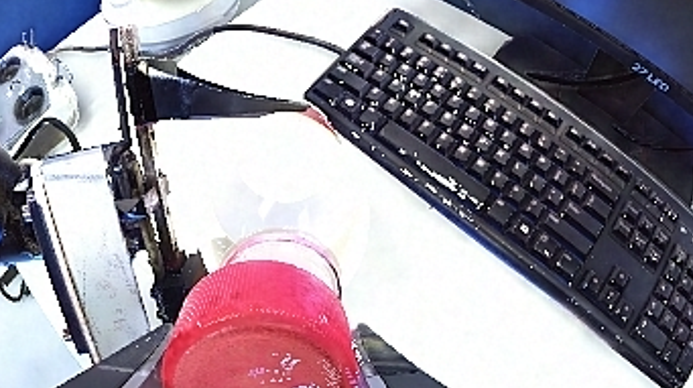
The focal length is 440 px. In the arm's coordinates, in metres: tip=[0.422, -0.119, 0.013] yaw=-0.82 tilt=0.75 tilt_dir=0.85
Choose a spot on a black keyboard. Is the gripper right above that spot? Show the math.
Black keyboard: at (626, 238)
Where the gripper would land: (274, 360)
Error right in the image ~ 0.264 m
Error up in the image ~ 0.090 m
Image right, in the arm's axes = (cos(yaw), sin(yaw)) = (cos(-0.82), sin(-0.82)) = (0.682, -0.731)
Image up, in the arm's axes = (-sin(yaw), cos(yaw)) = (0.731, 0.682)
Move = error right * image right + error up * image up = 0.264 * (0.682, -0.731) + 0.090 * (0.731, 0.682) = (0.246, -0.132) m
New position = tip + move = (0.422, -0.119) + (0.246, -0.132) = (0.668, -0.251) m
Distance to move = sqrt(0.246**2 + (-0.132)**2) = 0.279 m
Lined up (within 0.02 m)? 0.279 >= 0.02, so no
